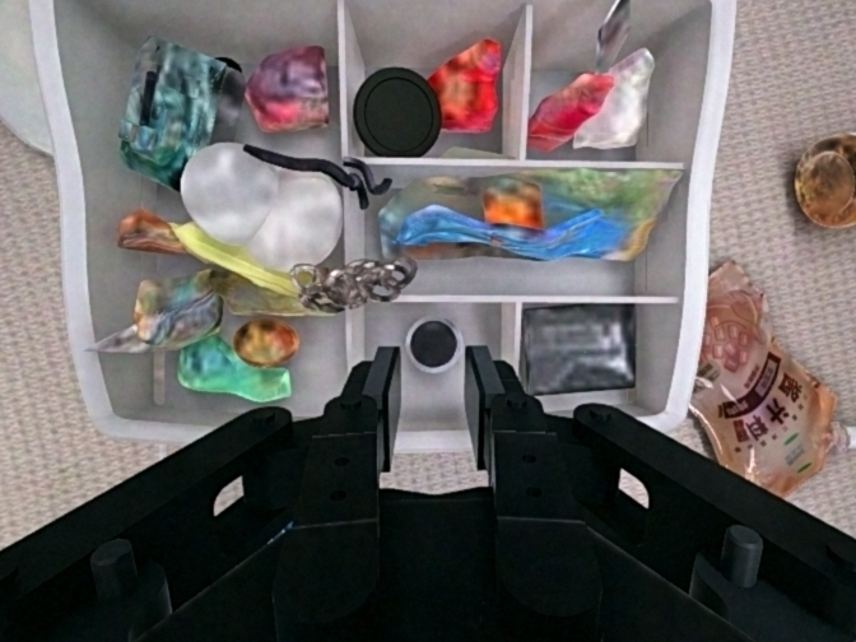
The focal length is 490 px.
The blue packet at x=545, y=206 — how long is it in cm? A rough figure will do.
Answer:
10 cm.
Which one's further back, the blue packet at x=545, y=206 or the black hair tie at x=270, y=157?
Answer:
The blue packet.
What distance is there between the teal packet at x=184, y=112 and the blue packet at x=545, y=206 in cm? A rough figure will do.
Answer:
13 cm.
